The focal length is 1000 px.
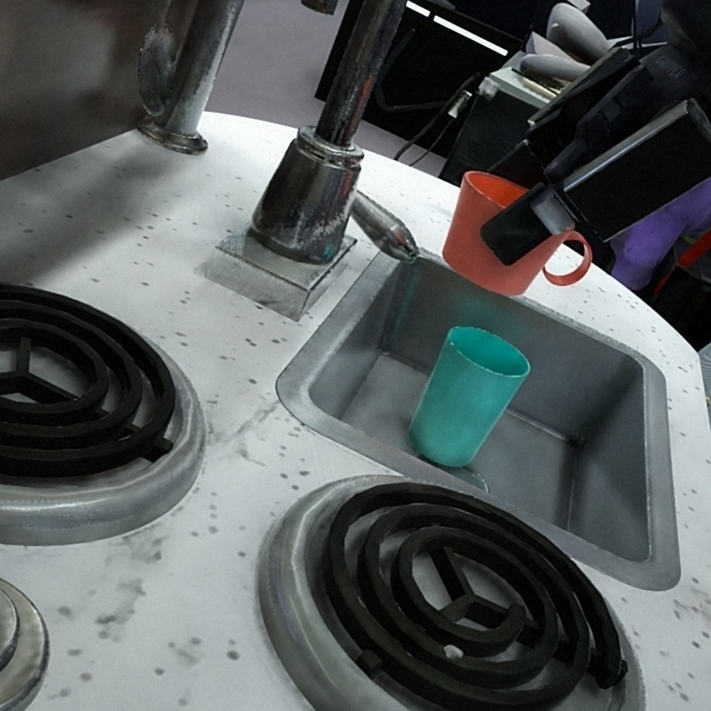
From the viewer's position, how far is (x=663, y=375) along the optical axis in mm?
598

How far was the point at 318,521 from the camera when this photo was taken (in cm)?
33.6

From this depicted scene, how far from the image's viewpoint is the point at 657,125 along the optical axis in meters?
0.39

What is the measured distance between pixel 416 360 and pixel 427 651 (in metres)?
0.35

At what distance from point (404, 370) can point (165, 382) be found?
28.9cm

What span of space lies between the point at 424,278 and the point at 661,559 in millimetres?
256

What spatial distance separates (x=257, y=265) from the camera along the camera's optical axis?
47.1 centimetres

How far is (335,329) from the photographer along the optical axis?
1.581 feet

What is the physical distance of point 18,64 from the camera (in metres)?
0.45

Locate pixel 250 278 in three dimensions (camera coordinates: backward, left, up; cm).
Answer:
(-47.4, 5.0, 3.6)

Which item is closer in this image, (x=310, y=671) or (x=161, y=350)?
(x=310, y=671)

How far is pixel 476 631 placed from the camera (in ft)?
1.00

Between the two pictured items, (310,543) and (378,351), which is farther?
(378,351)

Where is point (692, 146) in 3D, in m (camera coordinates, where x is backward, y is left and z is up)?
(-0.390, -0.133, 0.082)

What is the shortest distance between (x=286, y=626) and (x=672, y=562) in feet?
0.65

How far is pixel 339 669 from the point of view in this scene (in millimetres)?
281
